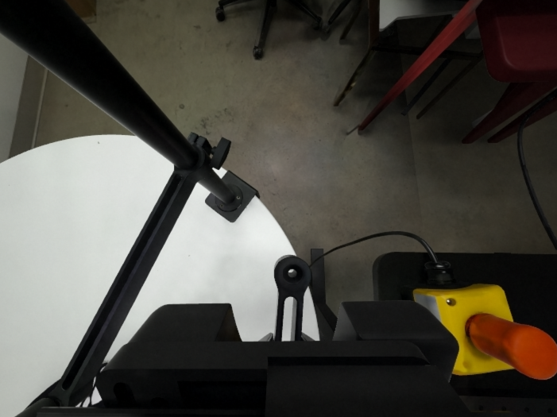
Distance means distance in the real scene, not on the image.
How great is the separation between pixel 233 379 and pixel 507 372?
1.286ft

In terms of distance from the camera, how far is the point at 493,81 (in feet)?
4.125

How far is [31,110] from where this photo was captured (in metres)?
1.155

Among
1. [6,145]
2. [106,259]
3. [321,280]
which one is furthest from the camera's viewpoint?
[6,145]

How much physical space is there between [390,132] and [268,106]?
0.768 m

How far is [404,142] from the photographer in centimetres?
118.0

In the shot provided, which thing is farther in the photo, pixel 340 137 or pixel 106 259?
pixel 340 137

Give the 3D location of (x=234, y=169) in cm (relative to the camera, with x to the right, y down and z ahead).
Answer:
(-27.7, -23.2, 114.2)

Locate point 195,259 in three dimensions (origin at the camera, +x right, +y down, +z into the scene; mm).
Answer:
(-167, 101, 366)

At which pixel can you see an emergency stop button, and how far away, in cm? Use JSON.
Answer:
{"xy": [535, 358], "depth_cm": 14.8}

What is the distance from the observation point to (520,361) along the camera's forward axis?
0.489ft

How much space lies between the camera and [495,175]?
1.147 meters

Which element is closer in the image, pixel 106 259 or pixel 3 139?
pixel 106 259

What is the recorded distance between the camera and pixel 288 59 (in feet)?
4.194

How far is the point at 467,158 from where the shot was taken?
1165mm

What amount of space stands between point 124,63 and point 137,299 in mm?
1662

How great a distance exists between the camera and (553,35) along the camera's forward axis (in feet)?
1.931

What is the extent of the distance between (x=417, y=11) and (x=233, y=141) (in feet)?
3.344
